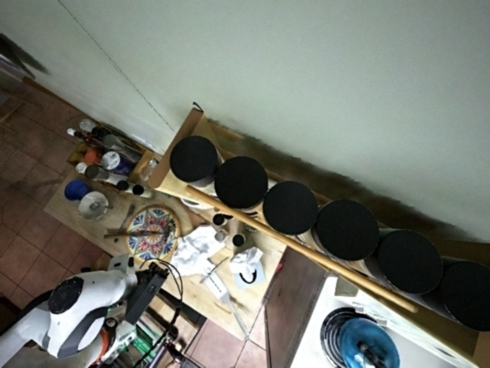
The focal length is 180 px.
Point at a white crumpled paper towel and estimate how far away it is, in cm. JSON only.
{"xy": [198, 254], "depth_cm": 82.1}
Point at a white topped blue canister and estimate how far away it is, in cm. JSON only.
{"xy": [112, 161], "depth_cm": 81.9}
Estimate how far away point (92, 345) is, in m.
0.620
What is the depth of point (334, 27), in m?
0.068
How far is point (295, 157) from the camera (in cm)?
18.6
